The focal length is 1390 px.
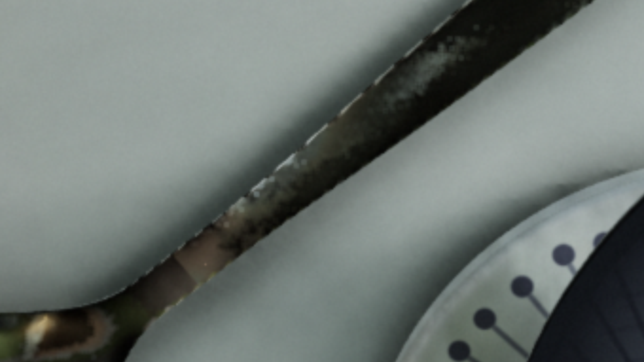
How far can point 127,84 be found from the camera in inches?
7.45

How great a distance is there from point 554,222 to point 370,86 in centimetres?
3.0

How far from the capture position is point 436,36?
0.178 metres

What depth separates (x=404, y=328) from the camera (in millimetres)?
192

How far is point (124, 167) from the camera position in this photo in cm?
19.2

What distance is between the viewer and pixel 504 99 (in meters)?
0.183

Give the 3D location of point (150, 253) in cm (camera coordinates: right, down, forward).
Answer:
(-2.4, 1.0, 19.4)

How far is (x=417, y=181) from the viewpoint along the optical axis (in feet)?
0.613

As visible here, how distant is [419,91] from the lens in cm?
17.9

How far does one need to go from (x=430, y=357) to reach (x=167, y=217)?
4.1 centimetres

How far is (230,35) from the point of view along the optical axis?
186mm

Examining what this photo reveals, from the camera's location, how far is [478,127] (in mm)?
184

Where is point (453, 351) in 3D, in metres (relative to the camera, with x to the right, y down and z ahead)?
(0.017, 0.023, 0.182)

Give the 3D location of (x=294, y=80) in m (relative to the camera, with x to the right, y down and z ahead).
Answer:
(-0.004, -0.013, 0.186)
